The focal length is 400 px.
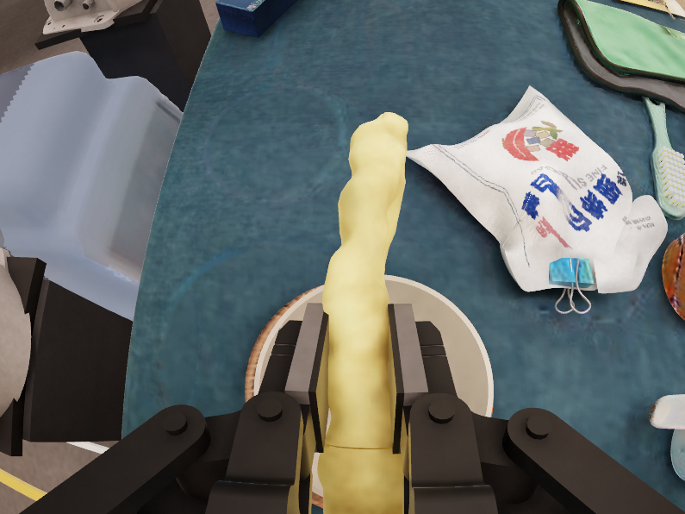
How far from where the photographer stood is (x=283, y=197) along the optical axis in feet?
0.979

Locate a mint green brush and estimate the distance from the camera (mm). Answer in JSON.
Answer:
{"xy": [675, 184], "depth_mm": 262}

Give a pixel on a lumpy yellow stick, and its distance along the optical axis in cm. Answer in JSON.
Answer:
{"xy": [351, 413], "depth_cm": 9.5}

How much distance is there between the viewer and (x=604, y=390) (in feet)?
0.753

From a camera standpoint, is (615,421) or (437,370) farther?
(615,421)

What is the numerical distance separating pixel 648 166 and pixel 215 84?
0.424 m

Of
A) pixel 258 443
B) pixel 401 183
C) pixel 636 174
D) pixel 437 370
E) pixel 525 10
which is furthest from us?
pixel 525 10

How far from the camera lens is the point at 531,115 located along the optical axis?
0.911 ft

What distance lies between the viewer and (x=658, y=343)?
23.6 cm

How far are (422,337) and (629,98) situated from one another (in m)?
0.405

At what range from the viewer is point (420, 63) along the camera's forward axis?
1.131 feet

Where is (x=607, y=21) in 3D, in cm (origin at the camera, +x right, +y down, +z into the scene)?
(31.0, -27.5, 34.1)

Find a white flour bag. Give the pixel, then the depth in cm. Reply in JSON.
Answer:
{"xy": [571, 203], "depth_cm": 23.6}

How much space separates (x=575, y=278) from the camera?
22.5cm

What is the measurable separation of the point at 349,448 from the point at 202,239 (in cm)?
23.4

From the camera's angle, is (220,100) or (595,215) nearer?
(595,215)

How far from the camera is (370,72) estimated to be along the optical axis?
34.3 cm

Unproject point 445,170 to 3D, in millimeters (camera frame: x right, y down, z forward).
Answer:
(72, -61, 272)

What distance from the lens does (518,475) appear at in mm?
64

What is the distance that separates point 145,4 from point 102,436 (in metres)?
0.513
